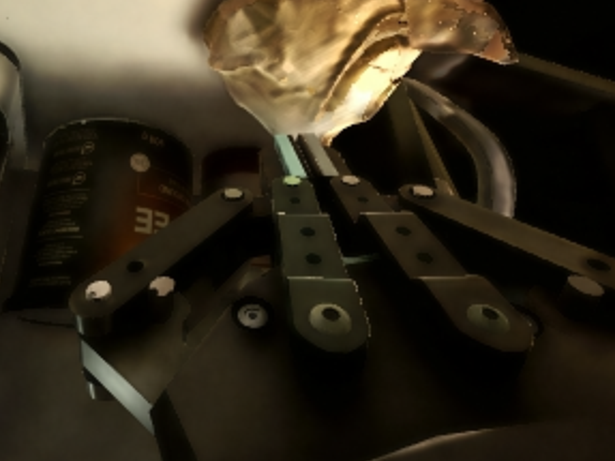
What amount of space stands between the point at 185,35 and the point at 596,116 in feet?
2.024

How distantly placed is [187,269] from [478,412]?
0.058m

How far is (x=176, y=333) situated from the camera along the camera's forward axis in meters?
0.088

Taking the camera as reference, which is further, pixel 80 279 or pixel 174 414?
pixel 80 279

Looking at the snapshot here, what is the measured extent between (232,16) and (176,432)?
8.33 inches

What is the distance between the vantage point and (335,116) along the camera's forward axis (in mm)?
268

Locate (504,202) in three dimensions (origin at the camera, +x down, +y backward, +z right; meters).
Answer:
(-0.031, -0.379, 0.140)

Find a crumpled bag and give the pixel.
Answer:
[316,52]

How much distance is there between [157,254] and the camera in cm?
9.3

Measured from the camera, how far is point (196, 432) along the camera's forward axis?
6.5 centimetres

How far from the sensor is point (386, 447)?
7.0cm

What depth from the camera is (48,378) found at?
16.27 inches

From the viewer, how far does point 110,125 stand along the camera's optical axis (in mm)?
321

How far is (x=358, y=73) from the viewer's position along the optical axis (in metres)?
0.243

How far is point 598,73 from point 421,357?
1267 millimetres

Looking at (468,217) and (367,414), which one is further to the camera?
(468,217)

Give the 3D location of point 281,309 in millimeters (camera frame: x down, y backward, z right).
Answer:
(14, -87, -8)

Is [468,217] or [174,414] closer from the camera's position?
[174,414]
